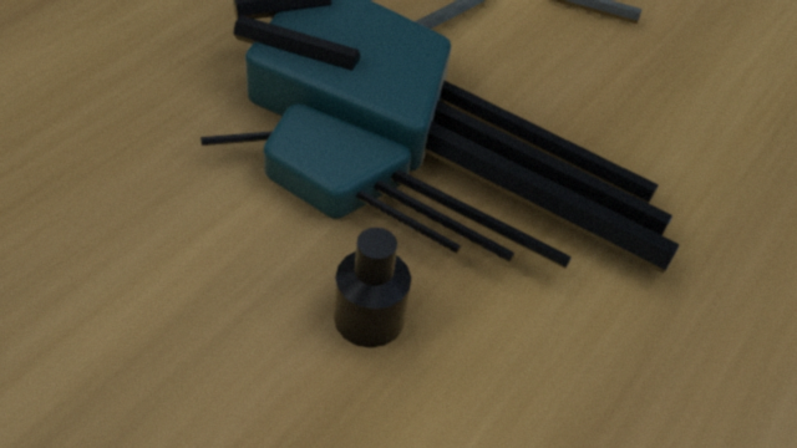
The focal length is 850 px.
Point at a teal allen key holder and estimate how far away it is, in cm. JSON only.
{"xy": [308, 64], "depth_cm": 26.8}
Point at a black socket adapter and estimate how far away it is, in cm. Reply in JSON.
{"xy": [361, 300], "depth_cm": 21.2}
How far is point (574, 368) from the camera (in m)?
0.227
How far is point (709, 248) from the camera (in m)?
0.259
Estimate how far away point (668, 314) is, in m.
0.241
